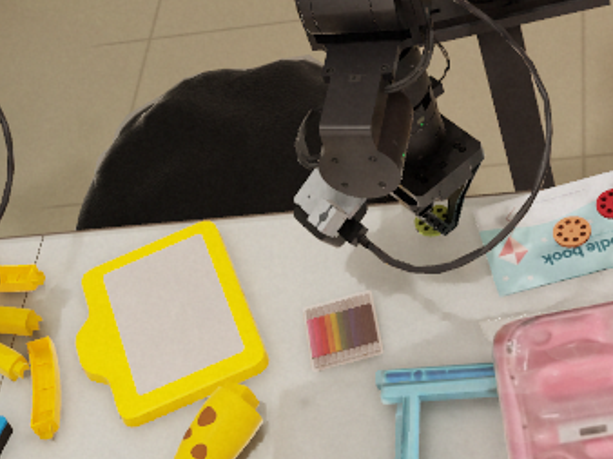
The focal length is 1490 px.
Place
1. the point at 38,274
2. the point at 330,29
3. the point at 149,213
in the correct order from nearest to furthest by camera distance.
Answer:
the point at 330,29 → the point at 38,274 → the point at 149,213

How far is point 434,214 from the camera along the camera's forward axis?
1143 millimetres

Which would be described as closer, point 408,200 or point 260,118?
point 408,200

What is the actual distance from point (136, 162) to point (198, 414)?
1.987 feet

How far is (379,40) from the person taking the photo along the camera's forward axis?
3.323ft

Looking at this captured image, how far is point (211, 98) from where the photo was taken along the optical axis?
172.0 centimetres

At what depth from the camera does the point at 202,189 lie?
1.619 meters

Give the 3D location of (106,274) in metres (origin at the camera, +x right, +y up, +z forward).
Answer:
(-0.173, -0.039, 1.290)

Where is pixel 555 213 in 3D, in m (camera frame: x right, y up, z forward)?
(0.203, 0.013, 1.217)

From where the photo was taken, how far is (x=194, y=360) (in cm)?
120.3

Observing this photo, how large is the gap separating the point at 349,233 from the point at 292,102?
598mm

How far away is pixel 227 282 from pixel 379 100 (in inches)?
12.21

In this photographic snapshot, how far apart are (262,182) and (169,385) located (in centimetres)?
45.0

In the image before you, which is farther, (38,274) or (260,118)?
(260,118)

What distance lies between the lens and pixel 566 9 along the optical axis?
1.370 metres

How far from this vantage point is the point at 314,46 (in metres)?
1.031

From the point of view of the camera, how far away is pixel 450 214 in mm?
1174
